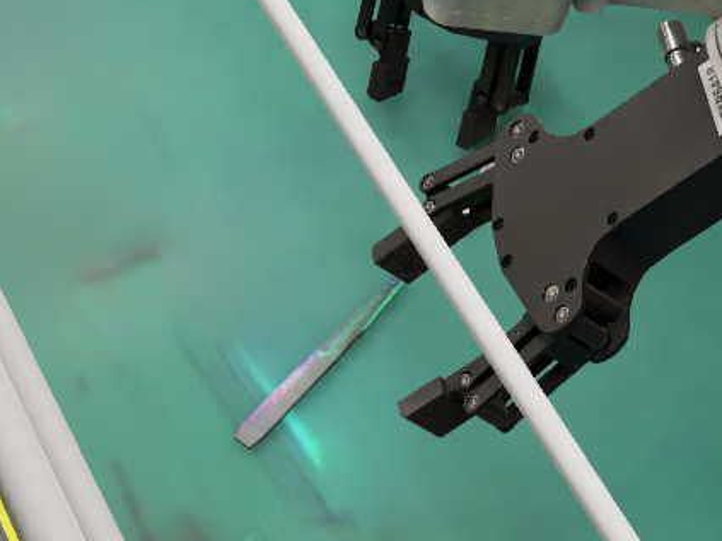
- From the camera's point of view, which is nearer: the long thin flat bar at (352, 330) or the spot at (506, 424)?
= spot at (506, 424)
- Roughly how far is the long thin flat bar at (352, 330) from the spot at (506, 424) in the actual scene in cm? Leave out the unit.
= 29.6
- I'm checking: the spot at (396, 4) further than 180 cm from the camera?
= no
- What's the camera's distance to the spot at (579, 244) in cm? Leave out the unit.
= 78.7
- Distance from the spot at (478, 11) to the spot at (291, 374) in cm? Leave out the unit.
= 40.3
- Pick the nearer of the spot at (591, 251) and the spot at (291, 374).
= spot at (591, 251)
